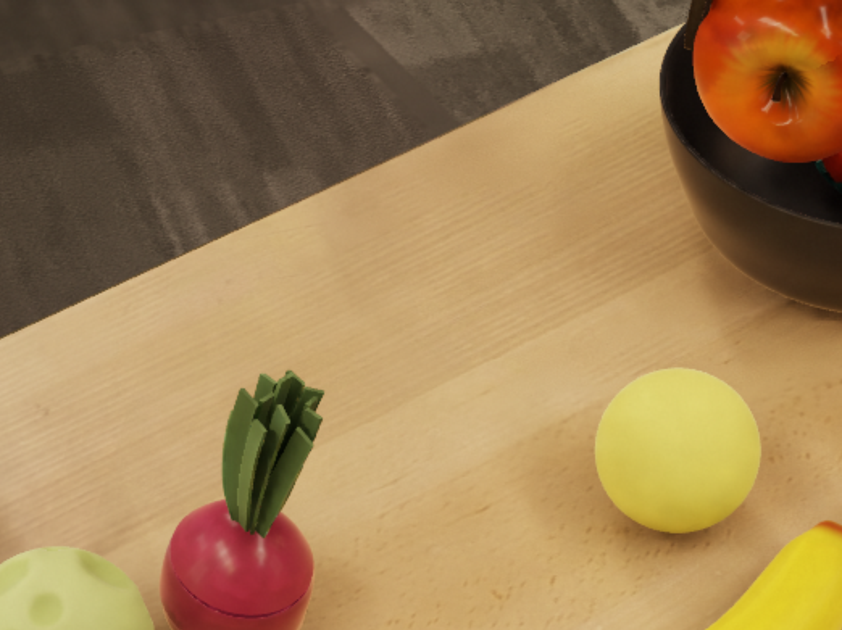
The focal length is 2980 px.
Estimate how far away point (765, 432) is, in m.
1.115
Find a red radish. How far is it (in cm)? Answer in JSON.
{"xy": [270, 439], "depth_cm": 95.0}
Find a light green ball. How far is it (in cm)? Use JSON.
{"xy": [55, 601], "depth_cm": 96.0}
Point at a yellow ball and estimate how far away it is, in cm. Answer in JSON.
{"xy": [673, 463], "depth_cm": 103.6}
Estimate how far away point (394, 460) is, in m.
1.101
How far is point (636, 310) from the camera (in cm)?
116.4
